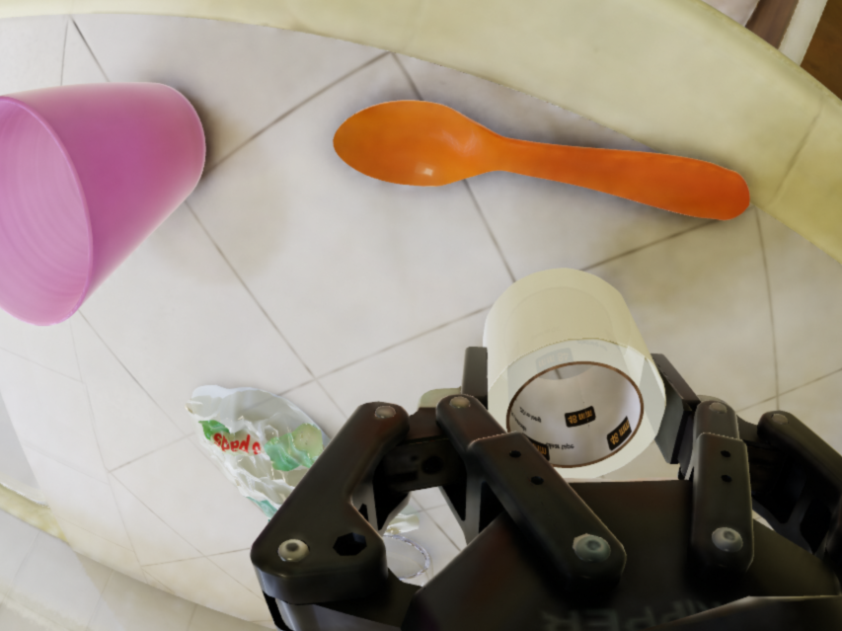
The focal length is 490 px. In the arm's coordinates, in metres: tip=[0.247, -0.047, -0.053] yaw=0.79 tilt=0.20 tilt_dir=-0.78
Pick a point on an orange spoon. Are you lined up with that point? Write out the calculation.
Orange spoon: at (449, 154)
Where the gripper would land: (549, 310)
Gap right in the image ~ -0.042 m
Gap up in the image ~ 0.065 m
Image right, in the arm's axes = (cos(yaw), sin(yaw)) = (cos(0.79), sin(0.79)) = (0.704, 0.710)
Image up, in the arm's axes = (-sin(yaw), cos(yaw)) = (-0.710, 0.704)
Move = gap right * image right + gap up * image up = -0.042 * (0.704, 0.710) + 0.065 * (-0.710, 0.704) = (-0.076, 0.016) m
Goal = tip + move = (0.247, -0.047) + (-0.076, 0.016) = (0.171, -0.031) m
Length of the move = sqrt((-0.076)**2 + 0.016**2) = 0.078 m
Lined up (within 0.02 m)? 0.078 >= 0.02, so no
